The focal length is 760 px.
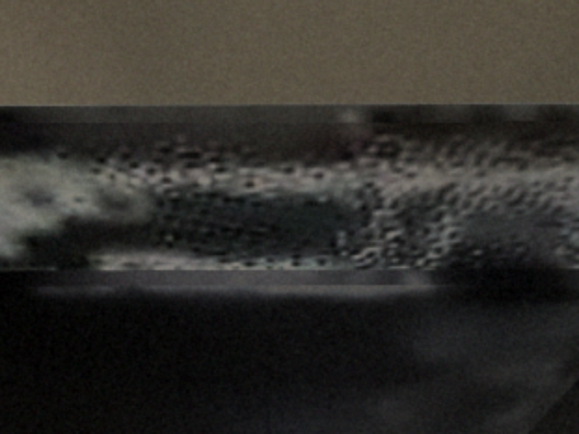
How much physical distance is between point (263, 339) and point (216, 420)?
18 millimetres

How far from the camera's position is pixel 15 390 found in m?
0.07

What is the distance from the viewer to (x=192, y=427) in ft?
0.26

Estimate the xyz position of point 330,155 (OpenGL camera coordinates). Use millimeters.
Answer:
(2, 4, -49)

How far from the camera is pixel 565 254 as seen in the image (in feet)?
0.20

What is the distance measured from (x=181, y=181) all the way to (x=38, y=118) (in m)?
0.01

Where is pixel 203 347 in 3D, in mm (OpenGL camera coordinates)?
(-8, -11, -65)

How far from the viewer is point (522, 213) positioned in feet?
0.18

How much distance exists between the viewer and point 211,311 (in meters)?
0.06

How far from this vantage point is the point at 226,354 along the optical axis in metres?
0.07

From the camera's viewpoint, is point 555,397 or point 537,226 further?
point 555,397

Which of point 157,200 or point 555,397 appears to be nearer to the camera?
point 157,200

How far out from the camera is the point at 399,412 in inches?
3.13

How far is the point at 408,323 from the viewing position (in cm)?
6.4
